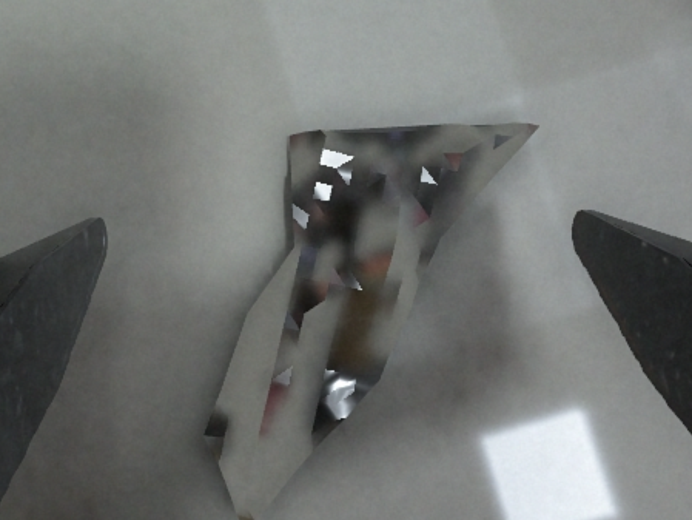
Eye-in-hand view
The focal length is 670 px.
**How far does the spot at pixel (150, 360) sit from the silver foil wrapper at (324, 301)?**
4 cm.

**How far off is the spot at pixel (384, 403) from the spot at pixel (409, 276)?**
3 cm.

**Depth estimate for the silver foil wrapper at (324, 301), please.**
13 cm.

**For the spot at pixel (409, 276) and the spot at pixel (680, 131), whose distance to the camera is larger?**
The spot at pixel (680, 131).

